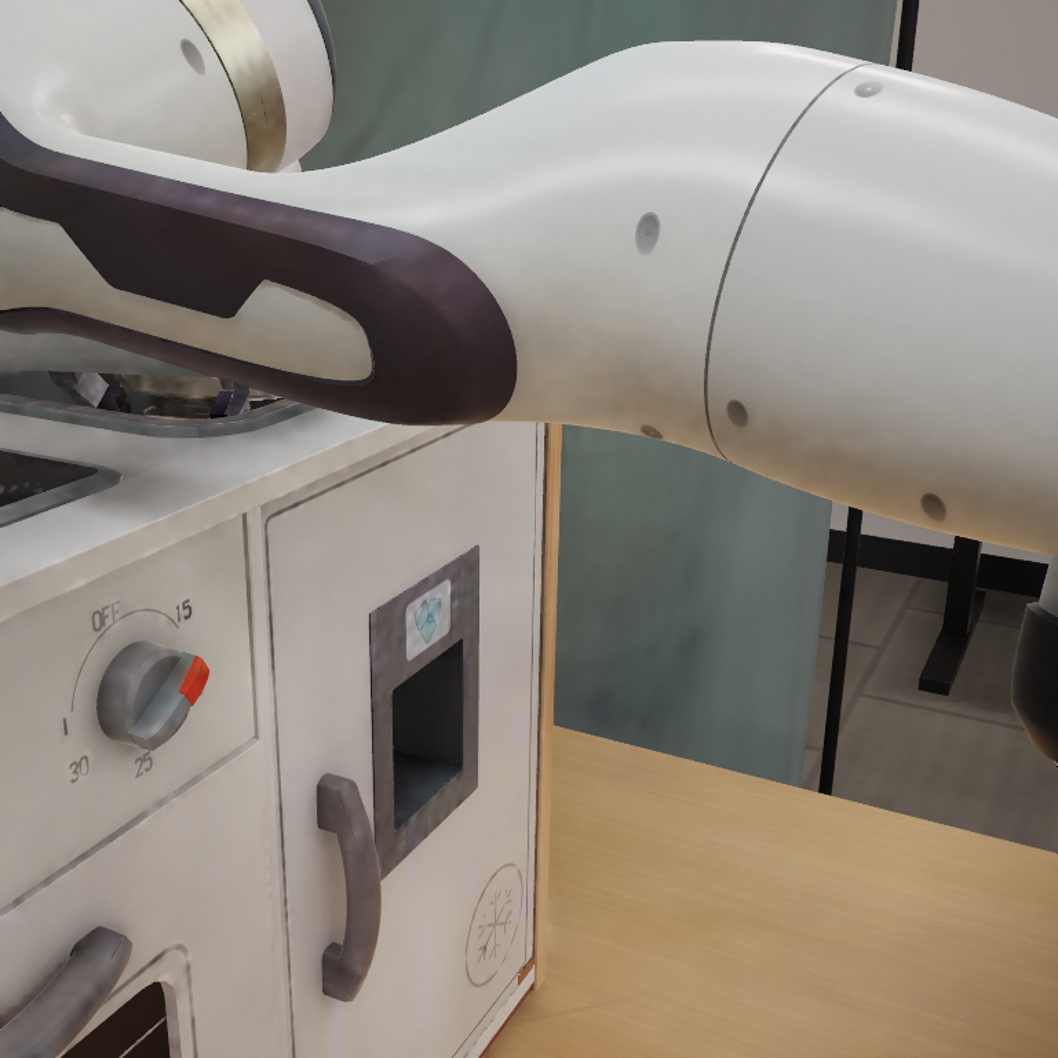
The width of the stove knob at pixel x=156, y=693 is 3.4 cm.
